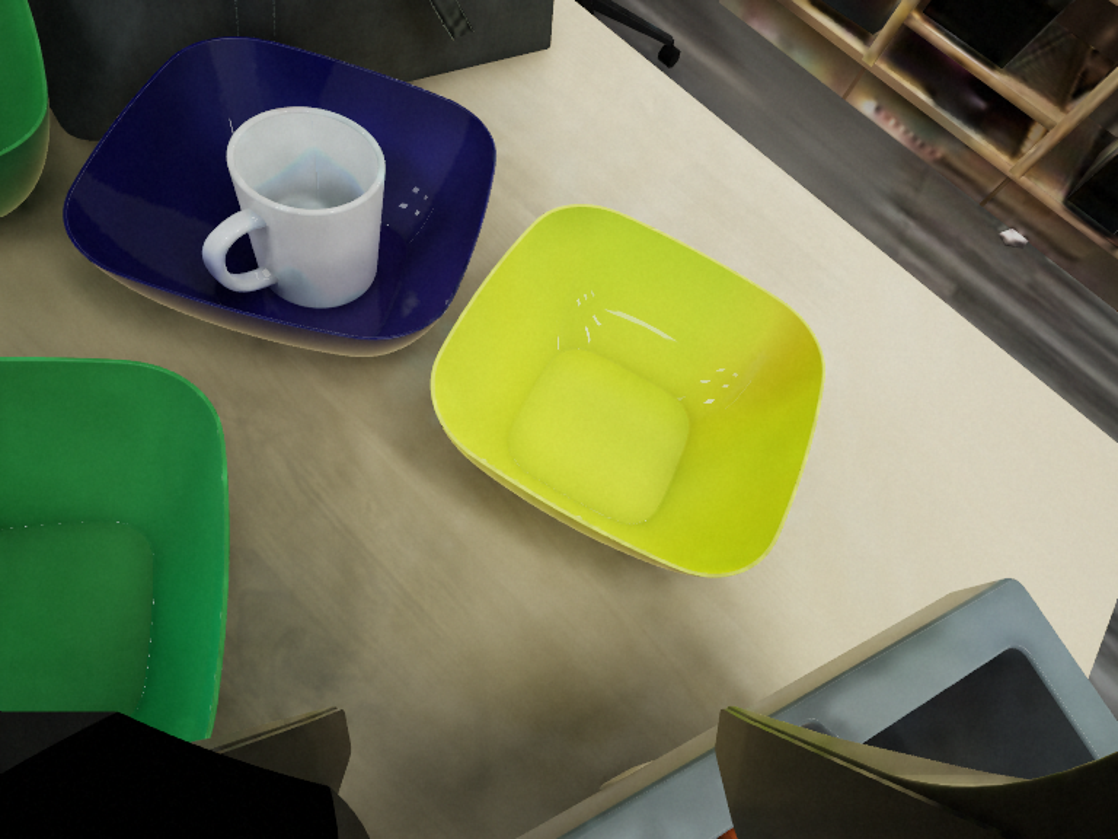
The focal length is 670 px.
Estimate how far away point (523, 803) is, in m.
0.323
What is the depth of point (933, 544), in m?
0.453
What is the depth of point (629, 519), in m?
0.402
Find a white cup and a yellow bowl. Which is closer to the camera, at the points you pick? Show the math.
White cup: at (331, 249), depth ~ 36.8 cm
Yellow bowl: at (626, 380), depth ~ 44.8 cm
Comparison: 36.8 < 44.8
Closer: white cup
